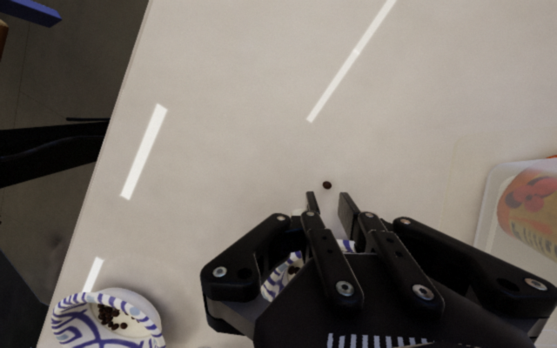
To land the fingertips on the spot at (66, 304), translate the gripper 11.5 inches to the left, 5.7 inches down and 0.3 inches forward.
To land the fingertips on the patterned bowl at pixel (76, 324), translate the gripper 12.5 inches to the left, 8.0 inches down and 1.0 inches forward.
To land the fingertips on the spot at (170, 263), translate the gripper 7.1 inches to the left, 4.3 inches down and 1.6 inches forward.
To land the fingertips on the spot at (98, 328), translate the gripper 12.0 inches to the left, 9.0 inches down and 1.5 inches forward.
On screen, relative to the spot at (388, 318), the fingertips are higher.
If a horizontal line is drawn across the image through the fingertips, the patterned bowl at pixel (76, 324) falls below it.
